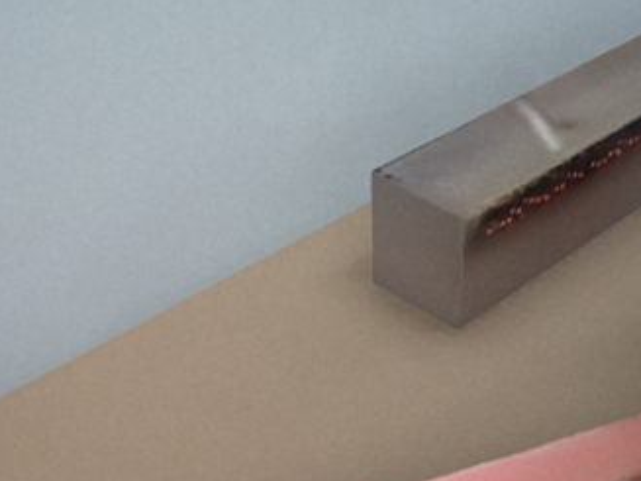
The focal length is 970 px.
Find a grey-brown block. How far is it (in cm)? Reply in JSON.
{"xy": [498, 232], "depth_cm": 20.1}
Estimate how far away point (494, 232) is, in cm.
20.0
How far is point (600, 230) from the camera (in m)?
0.222
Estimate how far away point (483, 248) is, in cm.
20.0
